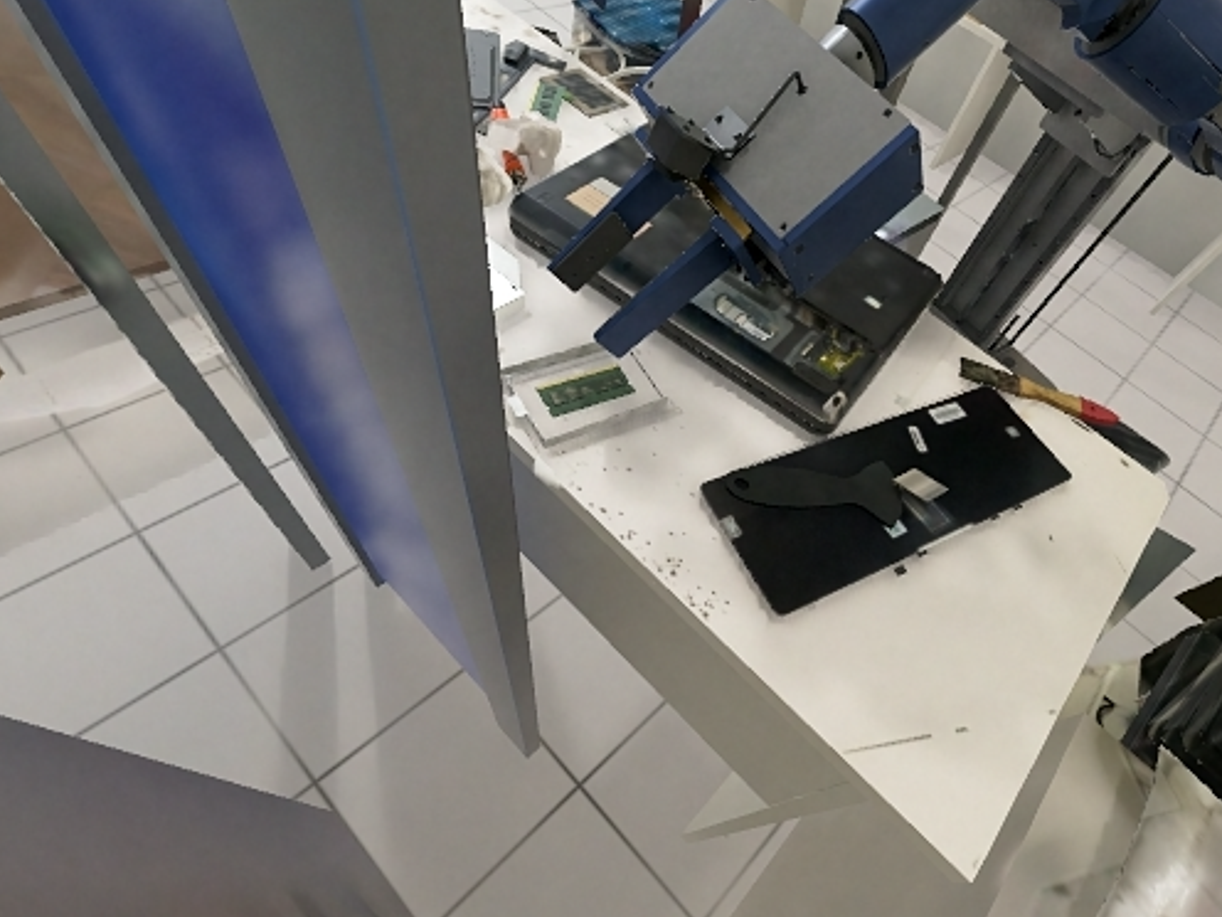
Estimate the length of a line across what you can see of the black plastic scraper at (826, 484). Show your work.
Actual span: about 12.1 cm
Edges: (736, 468), (901, 498)
Span in the image = sqrt((901 - 736)^2 + (498 - 468)^2) = 168 px
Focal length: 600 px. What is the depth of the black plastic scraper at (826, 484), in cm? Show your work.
Depth = focal length * actual span / span in the image = 600 * 12.1 / 168 = 43.2 cm
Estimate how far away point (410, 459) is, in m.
0.353
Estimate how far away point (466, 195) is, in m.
0.191
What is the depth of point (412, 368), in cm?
25.5
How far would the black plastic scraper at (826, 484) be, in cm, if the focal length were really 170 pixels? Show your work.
Depth = focal length * actual span / span in the image = 170 * 12.1 / 168 = 12.2 cm
